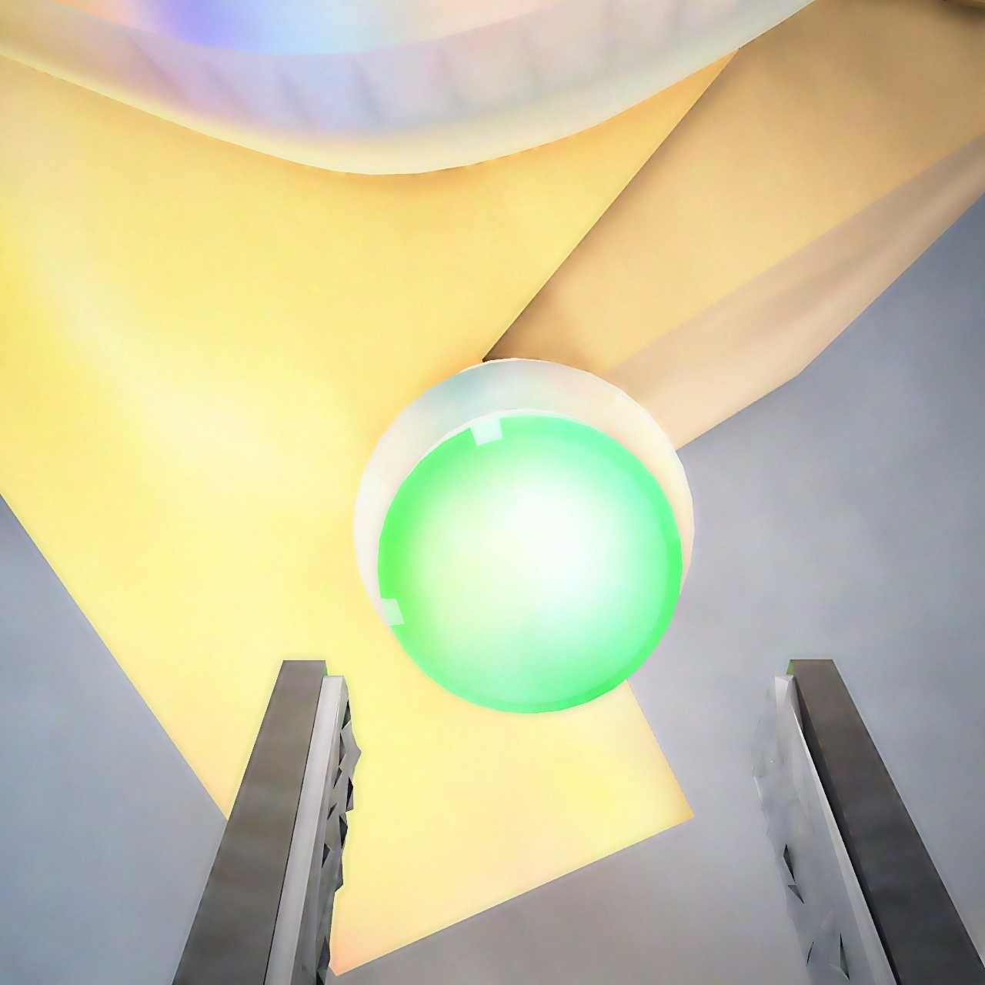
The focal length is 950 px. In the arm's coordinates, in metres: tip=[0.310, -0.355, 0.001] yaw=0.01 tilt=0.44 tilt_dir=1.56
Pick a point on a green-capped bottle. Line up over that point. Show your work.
Green-capped bottle: at (539, 600)
Spot straight below the gripper: (531, 578)
Error right in the picture ≈ 0.001 m
Error up in the picture ≈ -0.004 m
Picture right, in the arm's axes = (cos(yaw), sin(yaw)) = (cos(0.01), sin(0.01)) = (1.000, 0.010)
Picture up, in the arm's axes = (-sin(yaw), cos(yaw)) = (-0.010, 1.000)
Move = error right · picture right + error up · picture up = 0.001 · (1.000, 0.010) + (-0.004) · (-0.010, 1.000) = (0.001, -0.004) m
Goal = tip + move = (0.310, -0.355) + (0.001, -0.004) = (0.311, -0.359) m
Distance to move = √(0.001² + (-0.004)²) = 0.004 m
Already lined up (within 0.02 m)? 0.004 < 0.02, so yes
